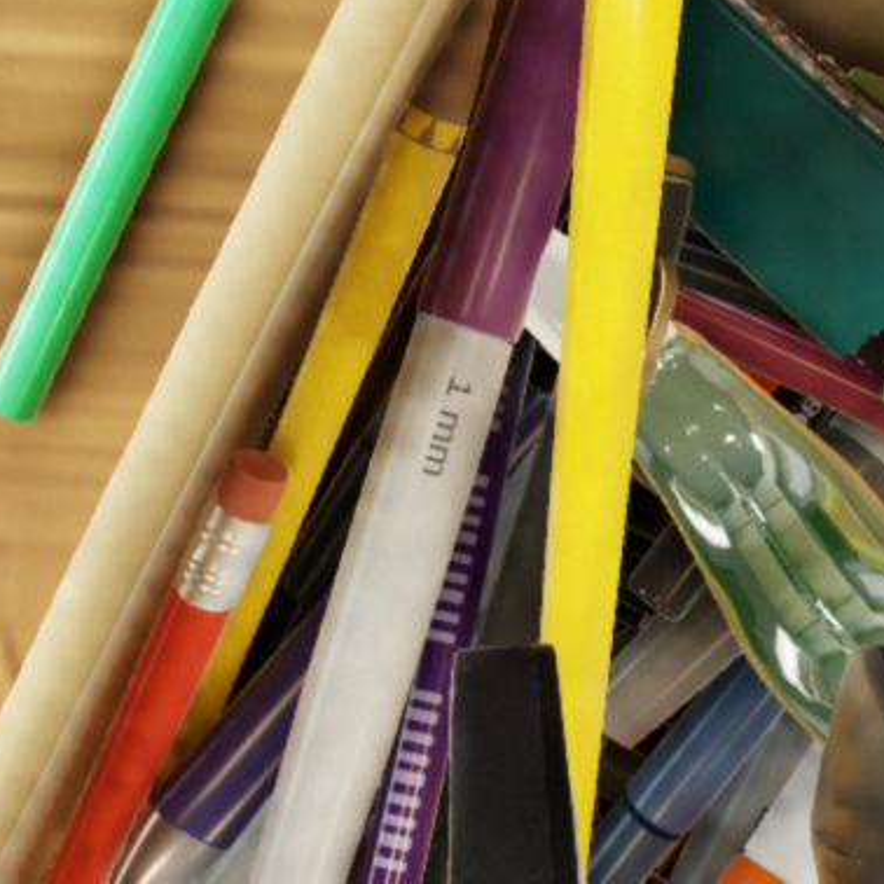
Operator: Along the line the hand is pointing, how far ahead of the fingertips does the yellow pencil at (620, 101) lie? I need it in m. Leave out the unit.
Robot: 0.027
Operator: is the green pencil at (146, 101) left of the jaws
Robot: yes
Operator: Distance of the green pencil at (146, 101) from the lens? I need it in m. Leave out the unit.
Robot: 0.177
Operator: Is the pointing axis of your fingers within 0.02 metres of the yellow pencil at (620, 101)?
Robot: no
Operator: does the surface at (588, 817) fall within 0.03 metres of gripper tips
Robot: no
